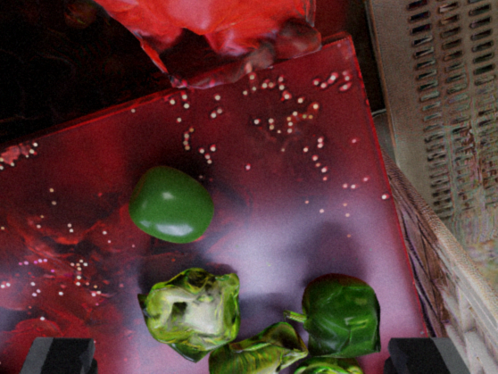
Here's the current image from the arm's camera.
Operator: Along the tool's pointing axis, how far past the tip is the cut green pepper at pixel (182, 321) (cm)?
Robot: around 26.5 cm
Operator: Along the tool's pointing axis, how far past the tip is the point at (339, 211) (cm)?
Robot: around 30.3 cm
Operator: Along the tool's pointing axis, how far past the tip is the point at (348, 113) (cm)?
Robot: around 30.1 cm
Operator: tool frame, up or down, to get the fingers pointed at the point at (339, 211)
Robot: down
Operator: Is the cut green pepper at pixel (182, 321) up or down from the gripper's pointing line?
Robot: down
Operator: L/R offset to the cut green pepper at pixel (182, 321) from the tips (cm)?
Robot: 3.6 cm to the left
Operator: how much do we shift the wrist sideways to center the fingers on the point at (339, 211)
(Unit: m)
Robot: 0.111 m to the right
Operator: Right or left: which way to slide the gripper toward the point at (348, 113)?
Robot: right
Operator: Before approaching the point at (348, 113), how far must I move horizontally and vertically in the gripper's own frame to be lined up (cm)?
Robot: 10.8 cm to the right, 4.5 cm down
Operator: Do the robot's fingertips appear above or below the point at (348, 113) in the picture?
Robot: below
